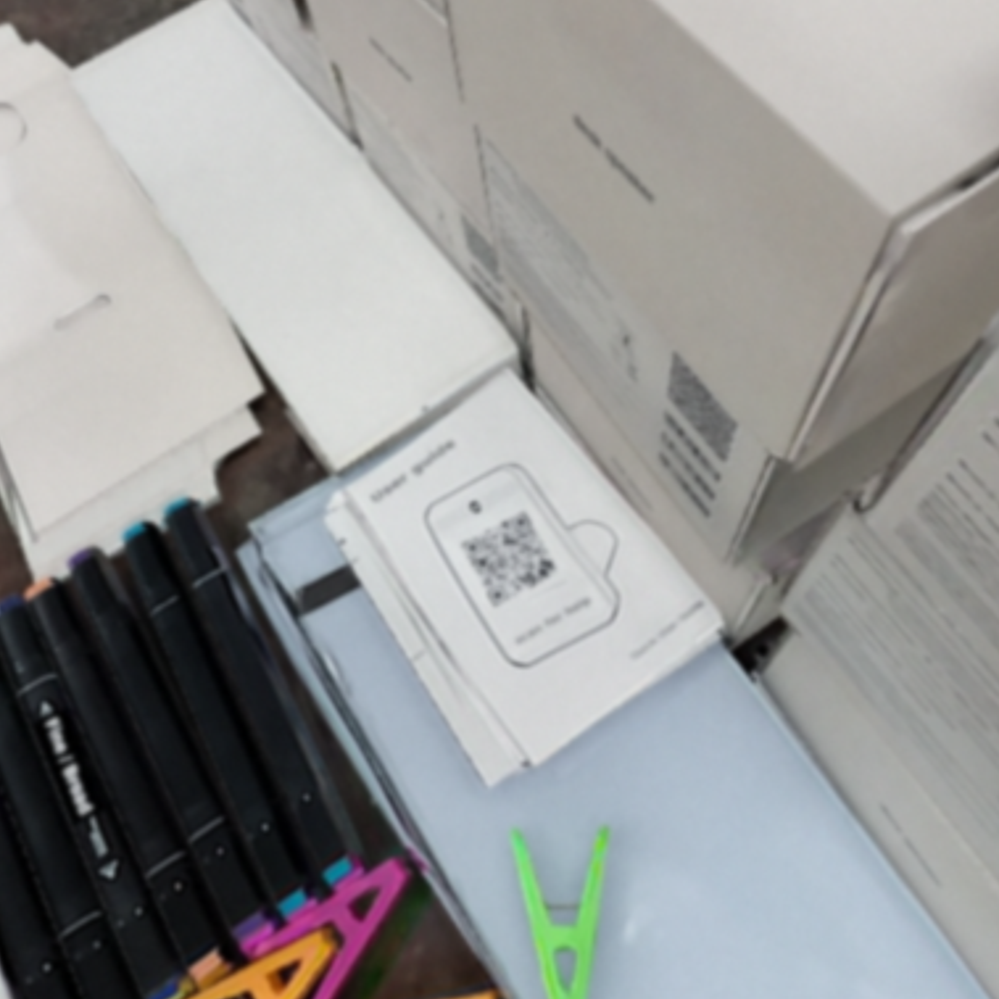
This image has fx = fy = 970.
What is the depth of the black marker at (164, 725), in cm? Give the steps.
Physical span ~ 11.4 cm
Opposite edges: (84, 548), (208, 821)
Span in the image = sqrt((208 - 84)**2 + (821 - 548)**2) = 300 px
Depth = focal length * physical span / span in the image = 970 * 11.4 / 300 = 36.9 cm
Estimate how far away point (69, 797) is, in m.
0.334
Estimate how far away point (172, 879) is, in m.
0.320
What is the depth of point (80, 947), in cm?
31.3
